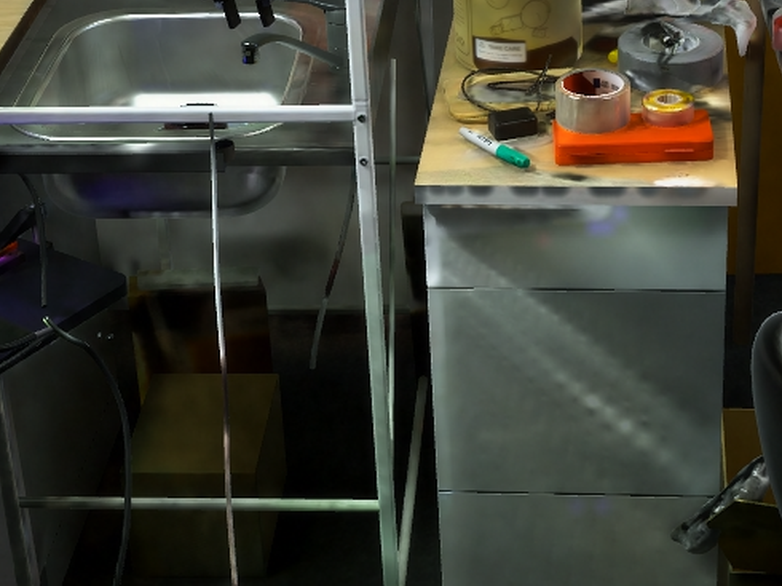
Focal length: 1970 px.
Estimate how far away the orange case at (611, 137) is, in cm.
246.2
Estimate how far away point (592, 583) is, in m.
2.725
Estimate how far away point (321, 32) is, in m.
2.893
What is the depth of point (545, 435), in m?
2.617
